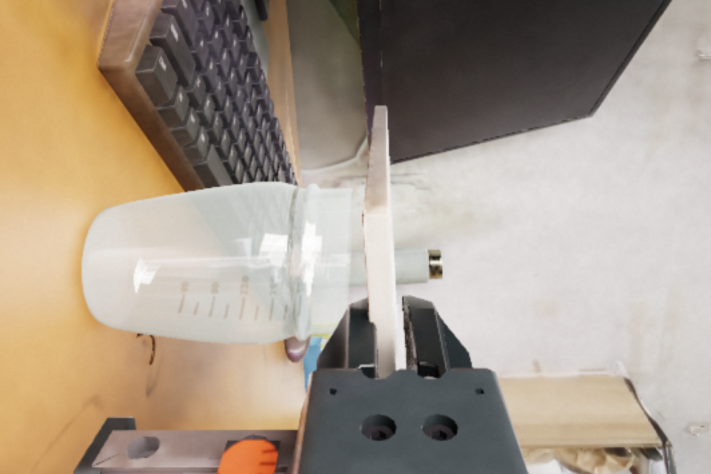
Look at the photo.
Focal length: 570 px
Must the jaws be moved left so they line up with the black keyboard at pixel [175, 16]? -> yes
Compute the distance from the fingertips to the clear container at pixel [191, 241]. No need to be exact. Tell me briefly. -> That's about 0.08 m.
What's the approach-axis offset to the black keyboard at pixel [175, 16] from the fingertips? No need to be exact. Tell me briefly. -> The black keyboard at pixel [175, 16]: 0.12 m.
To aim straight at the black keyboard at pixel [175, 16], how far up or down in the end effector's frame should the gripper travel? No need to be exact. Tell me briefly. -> 0.09 m up in the tool frame.
